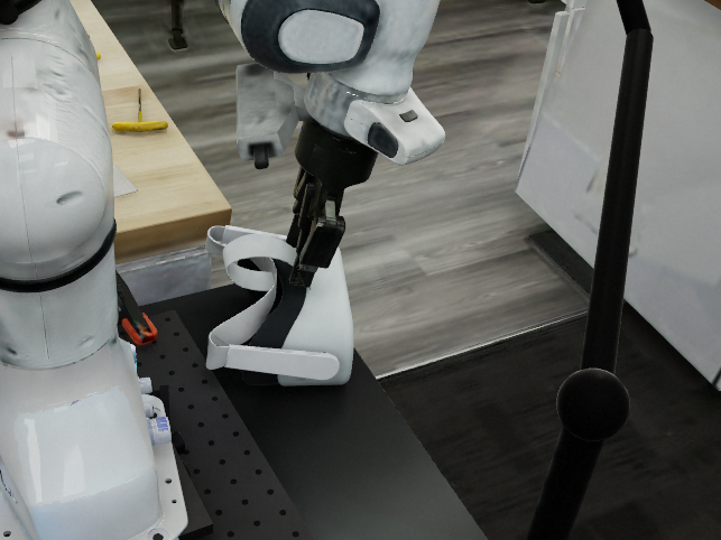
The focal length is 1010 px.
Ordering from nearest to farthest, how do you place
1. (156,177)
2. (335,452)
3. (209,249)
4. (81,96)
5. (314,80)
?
(81,96) → (314,80) → (335,452) → (209,249) → (156,177)

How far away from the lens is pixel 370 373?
105.1 centimetres

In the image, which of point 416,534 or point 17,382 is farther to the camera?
point 416,534

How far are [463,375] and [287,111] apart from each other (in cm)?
147.6

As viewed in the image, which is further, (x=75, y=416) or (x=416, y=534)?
(x=416, y=534)

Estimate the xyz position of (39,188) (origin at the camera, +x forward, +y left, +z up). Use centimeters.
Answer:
(58.4, 18.6, 4.7)

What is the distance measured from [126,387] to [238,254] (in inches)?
8.45

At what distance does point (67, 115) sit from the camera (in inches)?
23.93

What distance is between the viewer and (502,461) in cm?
208.0

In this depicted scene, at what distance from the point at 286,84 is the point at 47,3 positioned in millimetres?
281

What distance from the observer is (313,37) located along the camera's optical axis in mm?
779

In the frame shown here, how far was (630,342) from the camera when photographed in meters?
2.406

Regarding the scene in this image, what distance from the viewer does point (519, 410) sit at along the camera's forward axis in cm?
219.6

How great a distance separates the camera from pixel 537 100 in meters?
2.568

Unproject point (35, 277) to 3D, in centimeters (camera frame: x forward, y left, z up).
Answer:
(69.3, 22.4, -0.5)

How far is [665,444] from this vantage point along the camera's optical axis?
216.0 centimetres

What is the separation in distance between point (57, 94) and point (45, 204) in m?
0.073
